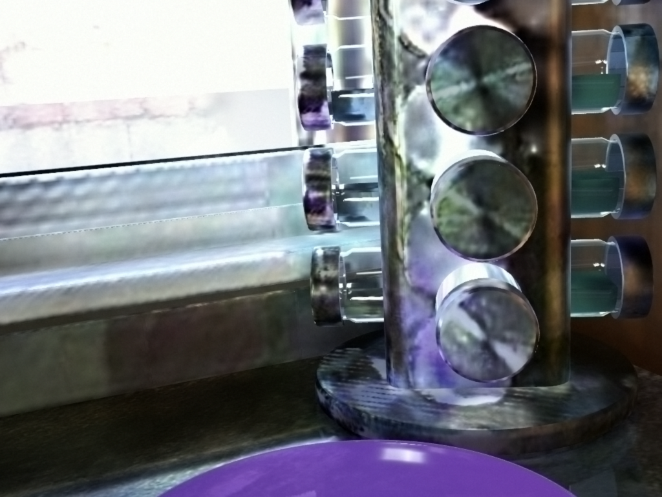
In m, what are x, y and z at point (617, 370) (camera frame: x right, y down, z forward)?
(0.157, 0.067, 0.449)

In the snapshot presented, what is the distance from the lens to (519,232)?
35.9 cm

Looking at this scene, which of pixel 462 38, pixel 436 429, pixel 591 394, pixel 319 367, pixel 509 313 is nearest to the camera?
pixel 462 38

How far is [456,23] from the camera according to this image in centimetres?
38.9

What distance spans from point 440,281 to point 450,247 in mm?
55

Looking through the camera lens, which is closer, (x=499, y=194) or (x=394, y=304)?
(x=499, y=194)

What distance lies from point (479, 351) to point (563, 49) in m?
0.15

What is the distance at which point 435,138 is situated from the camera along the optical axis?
0.40 metres

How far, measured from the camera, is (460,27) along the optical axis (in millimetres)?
389

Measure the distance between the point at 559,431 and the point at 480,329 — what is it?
6.9 cm

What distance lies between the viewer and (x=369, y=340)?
0.52m

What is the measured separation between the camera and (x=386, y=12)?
0.39 metres

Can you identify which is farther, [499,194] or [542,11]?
[542,11]

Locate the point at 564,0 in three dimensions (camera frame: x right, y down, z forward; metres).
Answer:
(0.110, -0.117, 0.385)

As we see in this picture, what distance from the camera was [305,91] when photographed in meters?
0.43

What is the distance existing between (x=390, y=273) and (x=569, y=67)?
13.4cm

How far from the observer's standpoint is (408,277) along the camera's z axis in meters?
0.42

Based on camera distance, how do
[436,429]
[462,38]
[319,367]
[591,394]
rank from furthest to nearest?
[319,367], [591,394], [436,429], [462,38]

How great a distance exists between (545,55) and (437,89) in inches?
2.83

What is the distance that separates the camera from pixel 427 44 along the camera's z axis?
0.39 meters

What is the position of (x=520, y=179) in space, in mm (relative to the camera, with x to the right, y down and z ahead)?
(82, -30, 354)

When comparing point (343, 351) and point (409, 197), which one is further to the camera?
point (343, 351)

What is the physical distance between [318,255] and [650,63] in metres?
0.20
